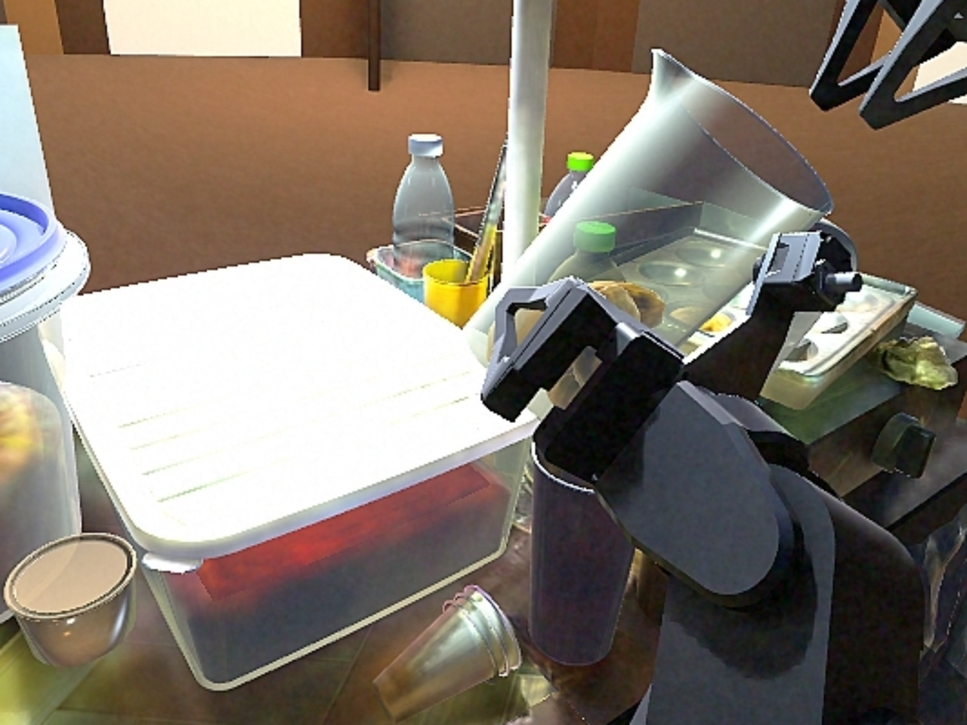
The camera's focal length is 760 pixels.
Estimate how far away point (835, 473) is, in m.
0.622
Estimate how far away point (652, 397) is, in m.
0.309
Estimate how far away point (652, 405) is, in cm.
30.6
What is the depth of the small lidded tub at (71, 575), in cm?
52.3
